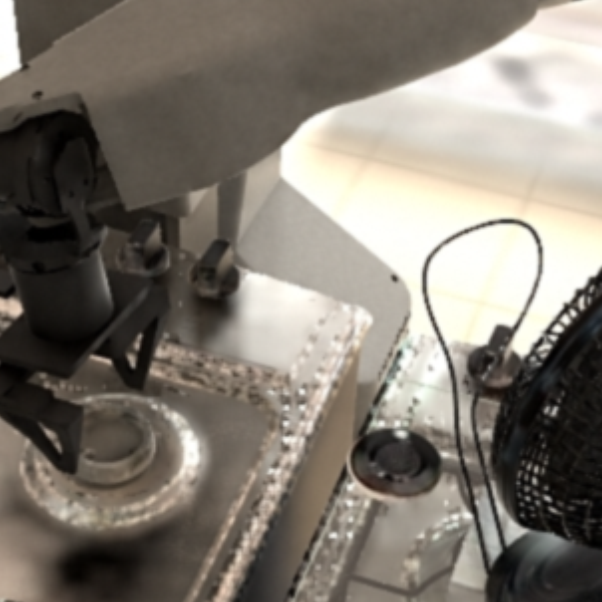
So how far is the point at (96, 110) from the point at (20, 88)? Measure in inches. 1.9 inches
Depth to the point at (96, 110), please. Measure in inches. 33.0 inches
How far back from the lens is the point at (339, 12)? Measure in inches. 33.9 inches
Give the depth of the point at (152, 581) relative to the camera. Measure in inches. 38.0 inches
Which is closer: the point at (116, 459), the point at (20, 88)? the point at (20, 88)
